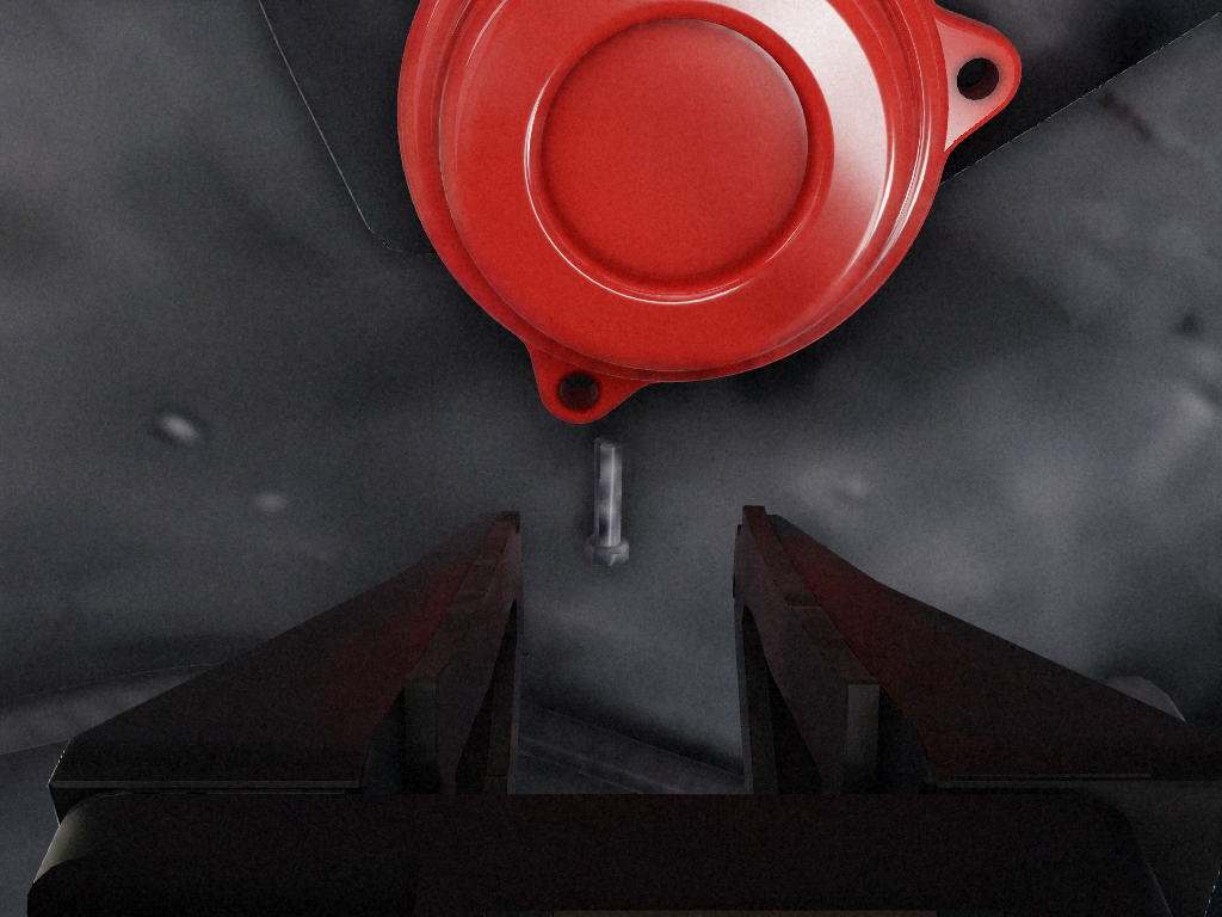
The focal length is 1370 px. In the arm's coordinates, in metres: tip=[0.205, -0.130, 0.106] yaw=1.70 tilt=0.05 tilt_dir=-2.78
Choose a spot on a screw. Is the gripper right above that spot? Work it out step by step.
Screw: pixel (604, 546)
Going straight down, the gripper lands at: (628, 446)
Error right in the picture ≈ -0.003 m
Error up in the picture ≈ -0.013 m
Picture right, in the arm's axes = (cos(yaw), sin(yaw)) = (cos(1.70), sin(1.70)) = (-0.129, 0.992)
Picture up, in the arm's axes = (-sin(yaw), cos(yaw)) = (-0.992, -0.129)
Move = error right * picture right + error up * picture up = -0.003 * (-0.129, 0.992) + (-0.013) * (-0.992, -0.129) = (0.013, -0.001) m
Goal = tip + move = (0.205, -0.130) + (0.013, -0.001) = (0.218, -0.131) m
Distance to move = sqrt(0.013^2 + (-0.001)^2) = 0.013 m
Lined up (within 0.02 m)? 0.013 < 0.02, so yes
